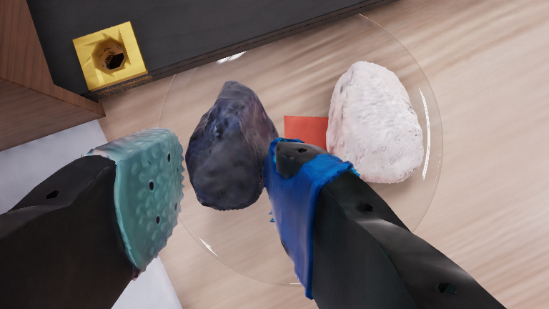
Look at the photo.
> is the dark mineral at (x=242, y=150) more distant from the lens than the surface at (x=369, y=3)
No
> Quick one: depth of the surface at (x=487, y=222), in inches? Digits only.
6.6
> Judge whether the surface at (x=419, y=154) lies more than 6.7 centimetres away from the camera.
Yes
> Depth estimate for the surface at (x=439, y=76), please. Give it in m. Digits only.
0.170
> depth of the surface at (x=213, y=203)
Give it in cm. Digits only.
12.2
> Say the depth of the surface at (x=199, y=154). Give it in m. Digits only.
0.117
